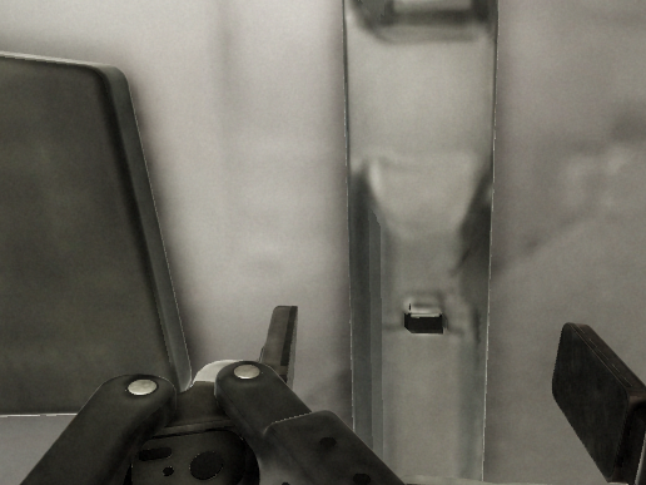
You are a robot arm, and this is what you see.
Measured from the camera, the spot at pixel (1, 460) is 25 centimetres away.
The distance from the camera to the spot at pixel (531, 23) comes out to 19 centimetres.
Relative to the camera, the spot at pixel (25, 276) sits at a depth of 20 centimetres.
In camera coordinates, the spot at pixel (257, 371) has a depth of 12 centimetres.
